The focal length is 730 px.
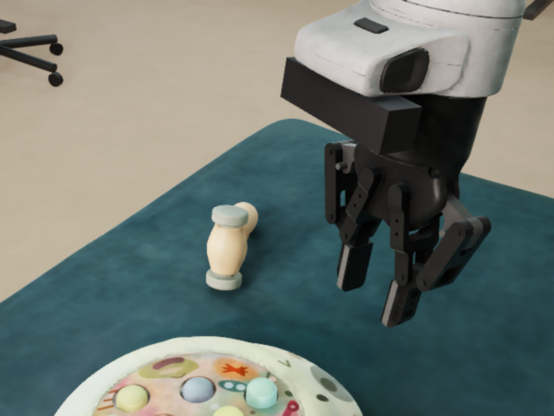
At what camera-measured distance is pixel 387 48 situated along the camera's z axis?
380 mm

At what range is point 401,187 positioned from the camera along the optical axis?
1.506ft

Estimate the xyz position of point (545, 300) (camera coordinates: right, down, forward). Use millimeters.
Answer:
(253, 87, 684)

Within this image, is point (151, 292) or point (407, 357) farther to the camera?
point (151, 292)

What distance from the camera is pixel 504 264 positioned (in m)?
0.73

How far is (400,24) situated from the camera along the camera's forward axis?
1.312 feet

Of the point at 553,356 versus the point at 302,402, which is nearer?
the point at 302,402

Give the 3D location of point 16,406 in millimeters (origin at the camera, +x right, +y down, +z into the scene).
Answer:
(-198, 150, 553)

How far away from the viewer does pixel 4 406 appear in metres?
0.55

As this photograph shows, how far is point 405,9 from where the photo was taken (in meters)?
0.40

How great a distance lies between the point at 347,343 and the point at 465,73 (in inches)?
11.58

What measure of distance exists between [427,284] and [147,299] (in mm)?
297

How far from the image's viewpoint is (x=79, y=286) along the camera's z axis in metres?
0.68

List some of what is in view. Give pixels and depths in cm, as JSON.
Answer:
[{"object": "beige mallet", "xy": [229, 236], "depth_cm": 65.3}]

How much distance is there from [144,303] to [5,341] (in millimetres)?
121

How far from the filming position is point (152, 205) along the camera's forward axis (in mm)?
804

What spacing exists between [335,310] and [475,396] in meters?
0.14

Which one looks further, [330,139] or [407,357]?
[330,139]
